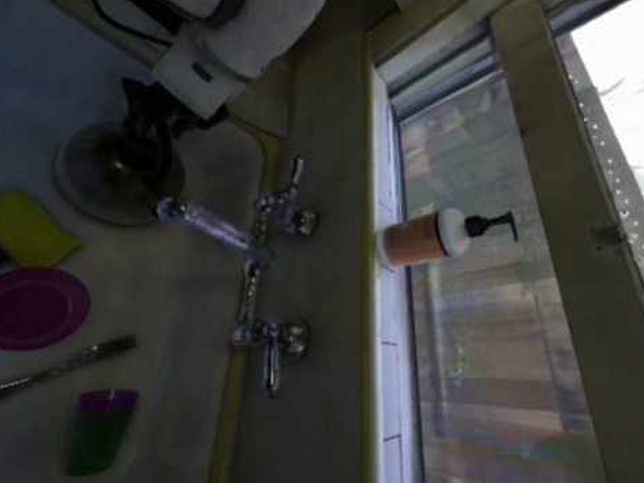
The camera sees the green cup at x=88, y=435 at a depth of 45.8cm.
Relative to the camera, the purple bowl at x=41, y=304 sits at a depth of 51.1cm.
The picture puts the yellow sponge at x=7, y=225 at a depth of 49.4cm.
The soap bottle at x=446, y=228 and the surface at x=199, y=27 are 35.0cm apart.
